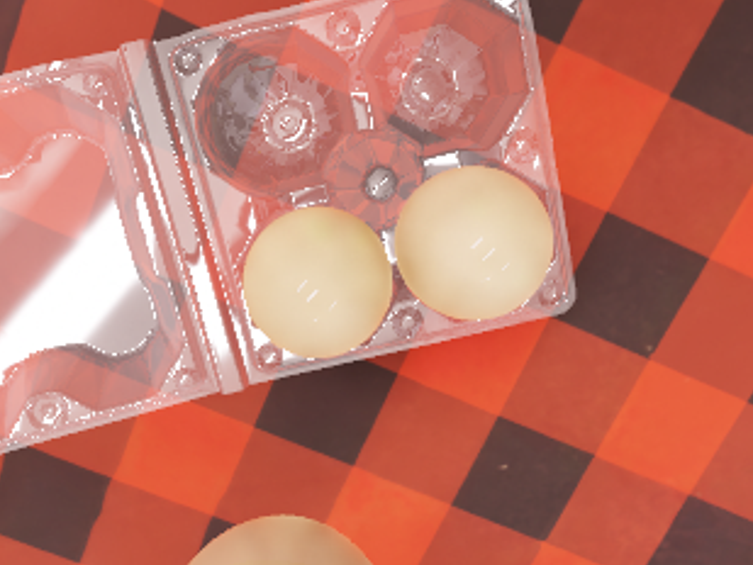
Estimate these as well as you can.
Q: How far into the scene is the egg at <318, 293>, counting from the camera?
A: Depth: 18 centimetres.
Q: What's the actual width across the egg at <318, 293>?
A: Just about 4 centimetres.
